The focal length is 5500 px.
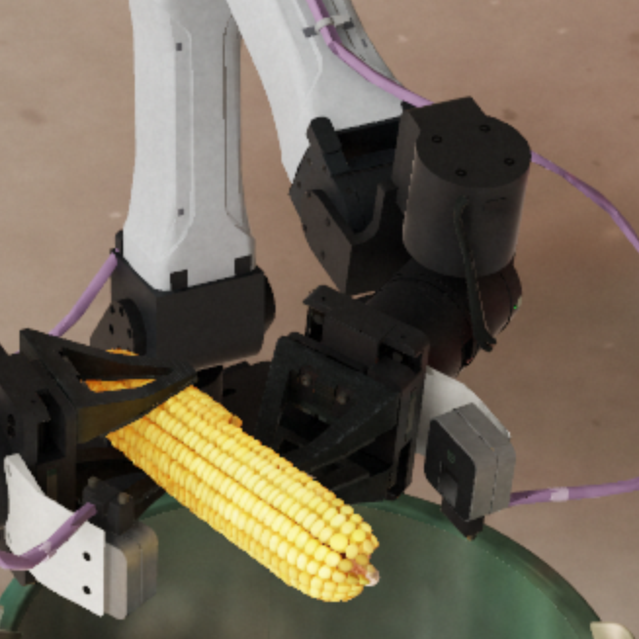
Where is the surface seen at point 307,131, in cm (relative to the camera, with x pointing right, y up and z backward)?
(-0.6, 9.4, -277.0)

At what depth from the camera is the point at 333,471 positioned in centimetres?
265.1

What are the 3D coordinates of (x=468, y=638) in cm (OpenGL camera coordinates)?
(7.5, -16.1, -277.8)

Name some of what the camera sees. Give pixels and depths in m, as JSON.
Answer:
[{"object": "partly shelled corn cob", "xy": [329, 555], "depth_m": 2.513}]

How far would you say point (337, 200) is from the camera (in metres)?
2.75

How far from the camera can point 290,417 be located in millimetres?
2685

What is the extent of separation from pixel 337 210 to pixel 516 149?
12.0cm

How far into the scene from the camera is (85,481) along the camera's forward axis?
2630mm

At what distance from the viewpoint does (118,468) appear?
2.63 metres

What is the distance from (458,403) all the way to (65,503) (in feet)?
0.69

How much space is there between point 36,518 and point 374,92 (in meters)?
0.36

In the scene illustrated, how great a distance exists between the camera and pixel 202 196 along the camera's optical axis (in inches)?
118.02

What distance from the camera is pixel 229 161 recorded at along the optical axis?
3.00 metres

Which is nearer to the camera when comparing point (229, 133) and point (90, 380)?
point (90, 380)

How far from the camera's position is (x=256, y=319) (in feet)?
10.00

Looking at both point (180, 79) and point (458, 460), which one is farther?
point (180, 79)

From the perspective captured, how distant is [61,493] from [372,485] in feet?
0.58

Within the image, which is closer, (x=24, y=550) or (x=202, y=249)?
(x=24, y=550)
